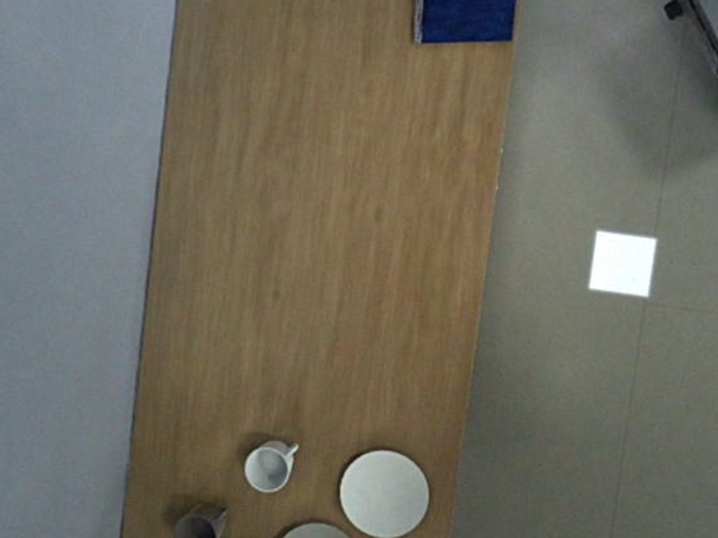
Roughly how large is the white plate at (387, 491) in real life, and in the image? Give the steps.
Real span ≈ 15.8 cm
Opposite edges: (353, 462), (415, 525)
Apparent span = sqrt((415 - 353)^2 + (525 - 462)^2) = 88 px
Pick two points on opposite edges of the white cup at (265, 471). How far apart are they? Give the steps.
Real span ≈ 8.6 cm
Opposite edges: (260, 490), (276, 441)
Apparent span = sqrt((276 - 260)^2 + (490 - 441)^2) = 52 px
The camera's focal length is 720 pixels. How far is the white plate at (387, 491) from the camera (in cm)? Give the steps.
Depth = focal length * real span / apparent span = 720 * 15.8 / 88 = 129.3 cm
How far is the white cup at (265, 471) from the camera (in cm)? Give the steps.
Depth = focal length * real span / apparent span = 720 * 8.6 / 52 = 119.1 cm
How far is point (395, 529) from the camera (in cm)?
129.3
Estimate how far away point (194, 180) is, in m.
1.306
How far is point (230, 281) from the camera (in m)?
1.310
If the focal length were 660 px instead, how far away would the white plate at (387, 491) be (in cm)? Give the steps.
Depth = focal length * real span / apparent span = 660 * 15.8 / 88 = 118.5 cm
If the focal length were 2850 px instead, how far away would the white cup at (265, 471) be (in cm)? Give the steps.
Depth = focal length * real span / apparent span = 2850 * 8.6 / 52 = 471.3 cm
